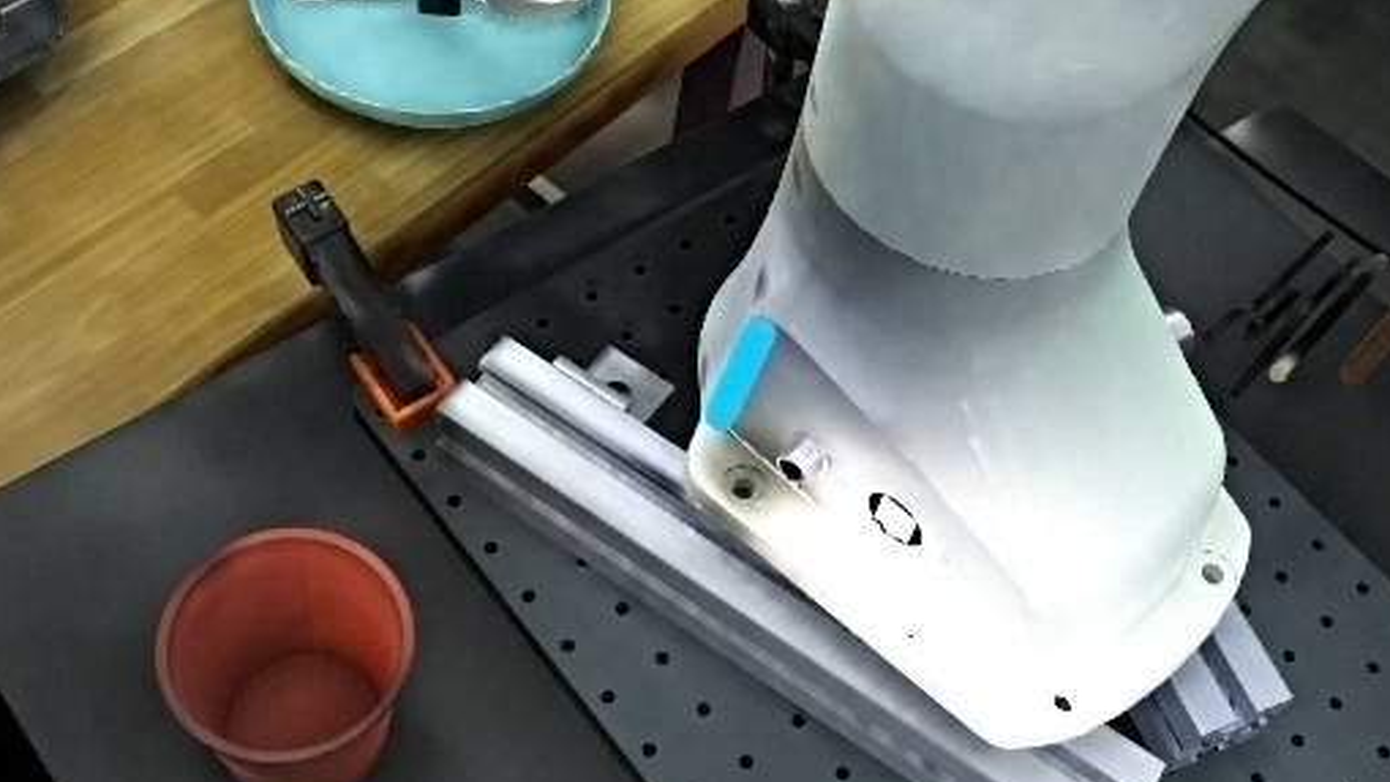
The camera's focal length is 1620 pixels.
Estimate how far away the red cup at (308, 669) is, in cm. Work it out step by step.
Real span: about 8.9 cm
Endpoints: (200, 561), (384, 745)
Span in pixels = sqrt((384 - 200)^2 + (745 - 561)^2) = 260 px
Depth = focal length * real span / span in pixels = 1620 * 8.9 / 260 = 55.5 cm
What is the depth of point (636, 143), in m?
1.767
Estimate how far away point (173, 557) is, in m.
0.616
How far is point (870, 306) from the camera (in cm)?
50.7
